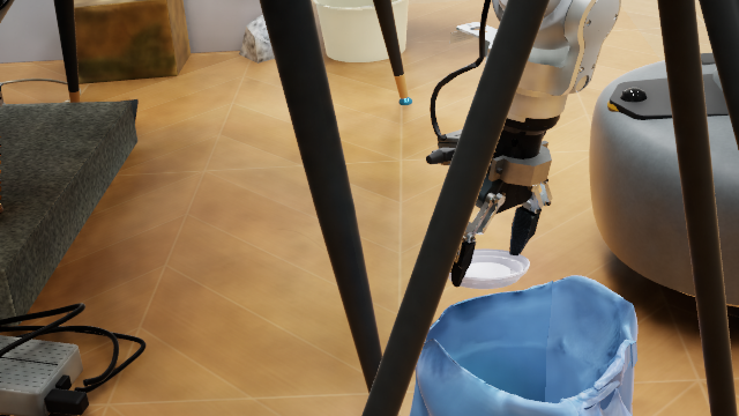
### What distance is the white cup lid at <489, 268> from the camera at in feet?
3.7 feet

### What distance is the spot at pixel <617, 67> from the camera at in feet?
8.5 feet

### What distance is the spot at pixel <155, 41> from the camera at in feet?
8.9 feet

